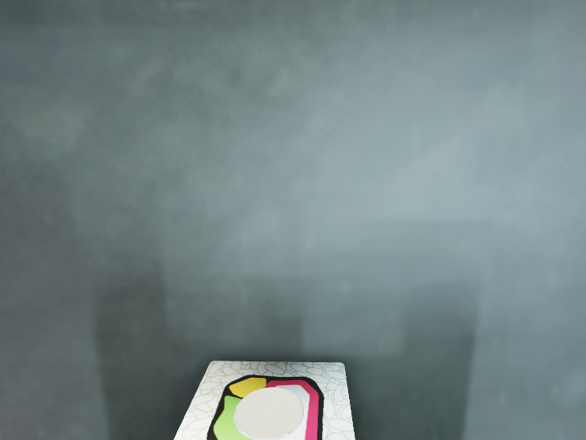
[request] How far does the camera sit from the surface at [260, 160]?
[reply] 85 mm.
[request] For the log: distance between the surface at [507, 310] and the surface at [315, 334]?
[reply] 53 mm.
[request] I'd like the distance from the camera to the surface at [315, 334].
[reply] 94 mm.
[request] Who is nearer to the camera, the surface at [417, 177] or the surface at [85, 418]?
[reply] The surface at [417, 177].
[request] What is the direct line distance between the surface at [417, 177] and the surface at [260, 160]?
[reply] 40 mm.
